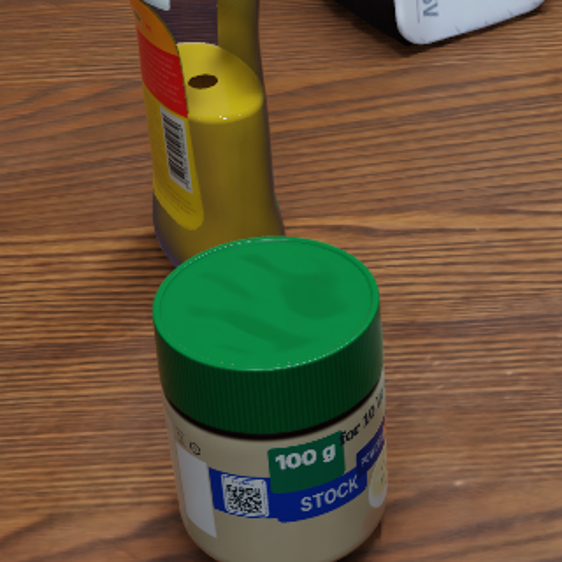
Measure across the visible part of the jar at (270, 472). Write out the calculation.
Actual span ≈ 6.4 cm
Endpoints: (175, 480), (385, 464)
Span in pixels = √((385 − 175)² + (480 − 464)²) = 211 px
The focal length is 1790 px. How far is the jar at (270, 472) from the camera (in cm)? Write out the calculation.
Distance = focal length × actual span / span in pixels = 1790 × 6.4 / 211 = 54.3 cm
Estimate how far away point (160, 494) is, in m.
0.59
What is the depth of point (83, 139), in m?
0.77
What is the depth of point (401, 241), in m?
0.70
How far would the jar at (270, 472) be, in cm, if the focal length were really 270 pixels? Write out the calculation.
Distance = focal length × actual span / span in pixels = 270 × 6.4 / 211 = 8.2 cm
